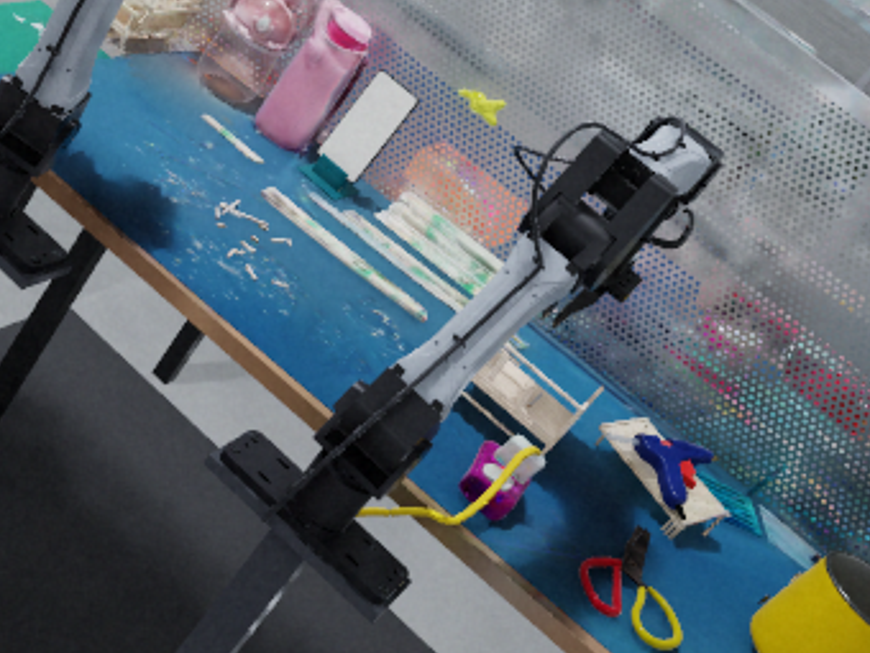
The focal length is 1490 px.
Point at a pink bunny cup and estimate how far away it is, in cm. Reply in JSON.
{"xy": [257, 26], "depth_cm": 204.3}
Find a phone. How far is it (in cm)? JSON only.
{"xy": [379, 101], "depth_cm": 203.1}
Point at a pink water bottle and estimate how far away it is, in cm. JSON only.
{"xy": [295, 101], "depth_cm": 205.6}
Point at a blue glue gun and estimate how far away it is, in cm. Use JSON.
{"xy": [684, 454], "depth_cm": 181.6}
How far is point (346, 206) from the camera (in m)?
2.041
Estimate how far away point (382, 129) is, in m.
2.029
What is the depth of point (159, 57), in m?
2.109
